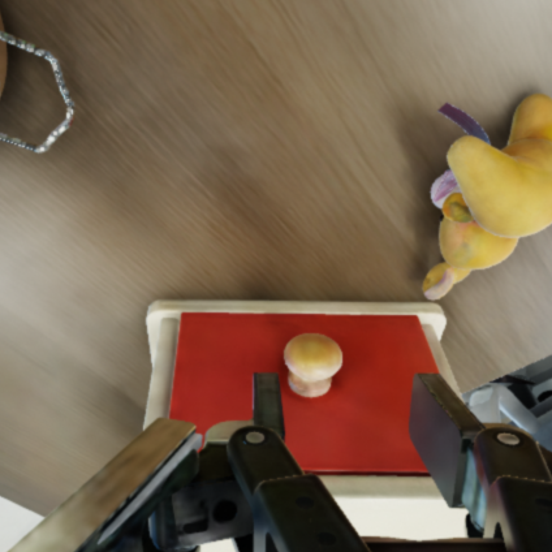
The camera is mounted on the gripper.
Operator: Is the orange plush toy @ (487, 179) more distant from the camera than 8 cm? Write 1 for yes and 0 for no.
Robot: 1
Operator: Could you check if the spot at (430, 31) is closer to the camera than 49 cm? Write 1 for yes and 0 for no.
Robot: 1
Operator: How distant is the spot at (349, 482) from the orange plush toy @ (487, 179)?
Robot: Close to 11.3 cm.
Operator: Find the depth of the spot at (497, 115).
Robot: The spot at (497, 115) sits about 22.2 cm away.
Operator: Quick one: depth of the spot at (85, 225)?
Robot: Around 24.1 cm.
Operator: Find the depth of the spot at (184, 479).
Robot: About 10.5 cm.
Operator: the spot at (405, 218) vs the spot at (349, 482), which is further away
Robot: That's the spot at (405, 218).
